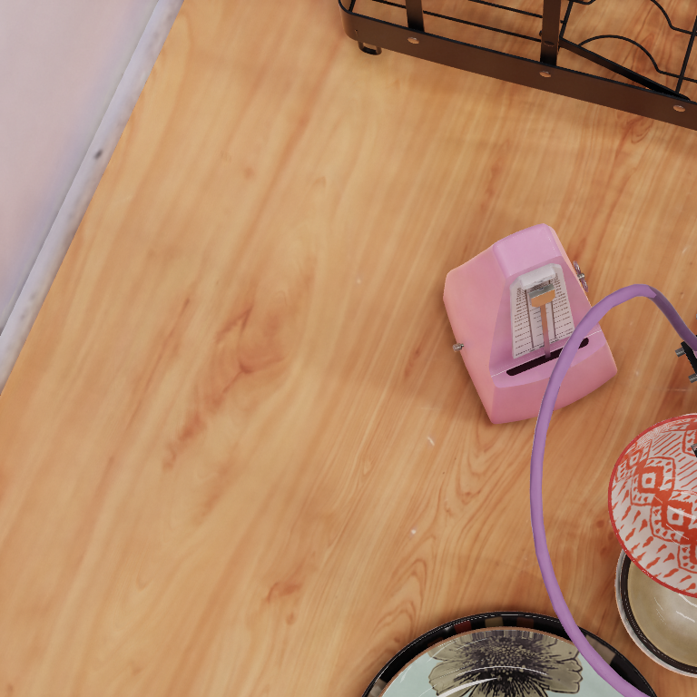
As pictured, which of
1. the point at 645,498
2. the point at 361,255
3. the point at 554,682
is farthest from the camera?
the point at 361,255

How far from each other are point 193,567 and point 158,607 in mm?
36

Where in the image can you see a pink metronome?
(502, 299)

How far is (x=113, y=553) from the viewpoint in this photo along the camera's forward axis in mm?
1532

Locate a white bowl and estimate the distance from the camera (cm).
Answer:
(621, 609), 143.2 cm

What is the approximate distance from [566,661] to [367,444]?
205 mm

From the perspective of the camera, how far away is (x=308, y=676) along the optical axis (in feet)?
4.929

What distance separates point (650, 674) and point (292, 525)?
10.31 inches

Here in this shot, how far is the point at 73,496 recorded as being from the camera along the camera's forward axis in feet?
5.064

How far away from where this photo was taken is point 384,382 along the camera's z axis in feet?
5.076

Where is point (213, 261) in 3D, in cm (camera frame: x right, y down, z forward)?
(-9.6, -6.1, 157.7)

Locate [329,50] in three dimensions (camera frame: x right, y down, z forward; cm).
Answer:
(-1.3, -21.6, 160.9)

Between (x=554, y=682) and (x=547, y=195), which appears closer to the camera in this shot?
(x=554, y=682)

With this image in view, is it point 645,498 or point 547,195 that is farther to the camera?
point 547,195

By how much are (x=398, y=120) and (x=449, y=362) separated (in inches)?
7.17

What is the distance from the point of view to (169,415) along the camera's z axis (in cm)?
155.2

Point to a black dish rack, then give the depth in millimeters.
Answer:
(671, 110), 1524 millimeters

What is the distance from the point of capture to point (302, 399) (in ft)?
5.080

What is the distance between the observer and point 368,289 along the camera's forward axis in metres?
1.564

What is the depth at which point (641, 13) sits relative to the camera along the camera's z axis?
159.9 centimetres
